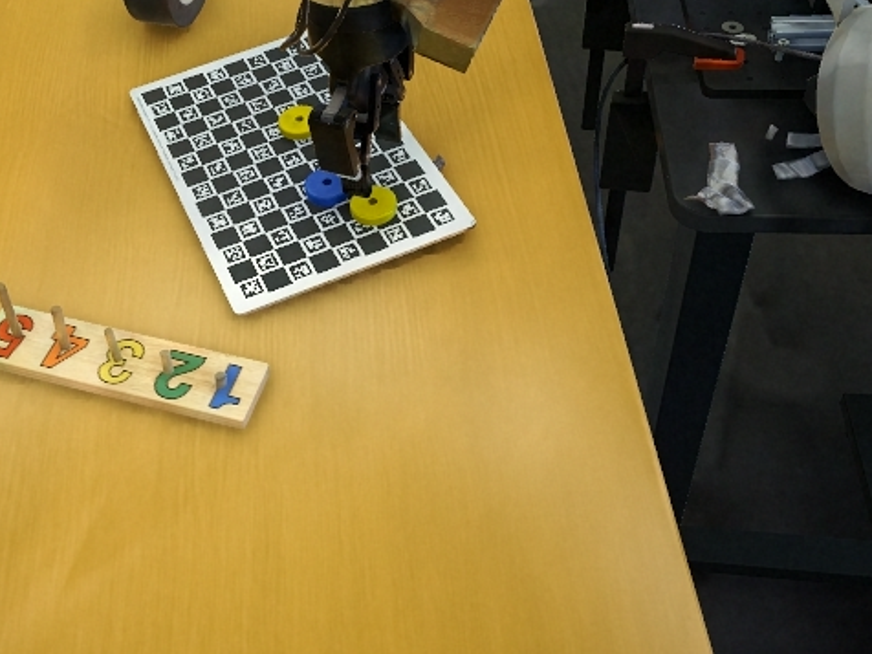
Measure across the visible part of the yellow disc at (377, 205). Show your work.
True size ≈ 3.7 cm
Opposite edges: (349, 205), (397, 205)
Apparent size = 397 - 349 = 48 px
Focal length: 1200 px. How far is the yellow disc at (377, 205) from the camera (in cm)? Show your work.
Depth = focal length * true size / apparent size = 1200 * 3.7 / 48 = 92.5 cm
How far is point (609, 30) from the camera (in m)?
1.308
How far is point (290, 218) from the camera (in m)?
0.964
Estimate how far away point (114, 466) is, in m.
0.817
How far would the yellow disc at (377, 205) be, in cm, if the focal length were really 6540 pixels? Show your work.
Depth = focal length * true size / apparent size = 6540 * 3.7 / 48 = 504.1 cm
